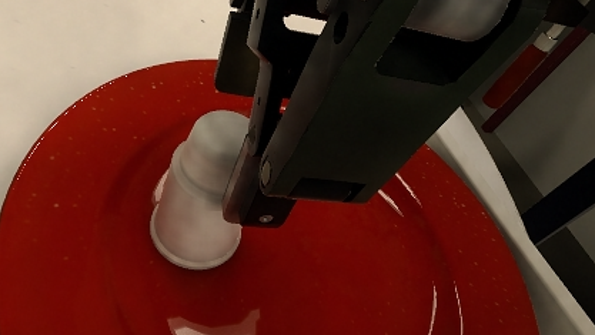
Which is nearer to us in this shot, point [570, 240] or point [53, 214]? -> Looks like point [53, 214].
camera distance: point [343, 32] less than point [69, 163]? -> Yes
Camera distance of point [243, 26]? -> About 16.2 centimetres.
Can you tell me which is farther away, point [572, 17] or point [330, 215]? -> Point [572, 17] is deeper.
